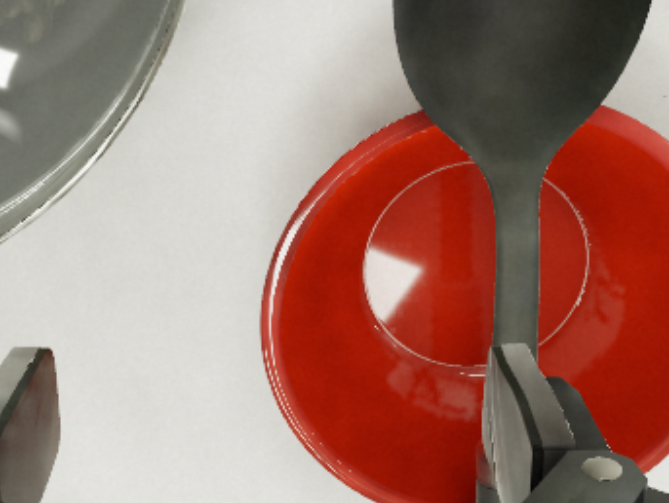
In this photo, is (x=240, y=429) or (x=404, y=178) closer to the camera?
(x=404, y=178)

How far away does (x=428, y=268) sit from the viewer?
15.88 inches

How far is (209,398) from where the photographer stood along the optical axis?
16.83 inches

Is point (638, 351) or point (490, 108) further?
point (638, 351)

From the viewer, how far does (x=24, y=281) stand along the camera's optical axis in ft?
1.329

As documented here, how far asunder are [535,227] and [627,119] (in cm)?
4.7

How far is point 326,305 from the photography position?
39.3 cm

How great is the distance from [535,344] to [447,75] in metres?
0.089

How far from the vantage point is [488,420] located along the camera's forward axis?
0.184 m

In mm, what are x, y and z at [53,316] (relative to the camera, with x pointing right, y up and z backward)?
(-111, -26, -411)

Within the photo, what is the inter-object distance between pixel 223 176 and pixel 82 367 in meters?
0.100

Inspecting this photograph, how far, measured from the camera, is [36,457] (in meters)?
0.171

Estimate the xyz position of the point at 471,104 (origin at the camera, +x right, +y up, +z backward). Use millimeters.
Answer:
(42, 45, -322)

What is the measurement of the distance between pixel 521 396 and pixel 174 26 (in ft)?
0.450

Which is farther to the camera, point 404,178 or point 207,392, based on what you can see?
point 207,392

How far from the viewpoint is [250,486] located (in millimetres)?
444

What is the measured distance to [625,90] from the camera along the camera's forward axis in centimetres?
38.5

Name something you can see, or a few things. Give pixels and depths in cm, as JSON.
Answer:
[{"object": "black utensil", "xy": [521, 67], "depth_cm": 32.4}]
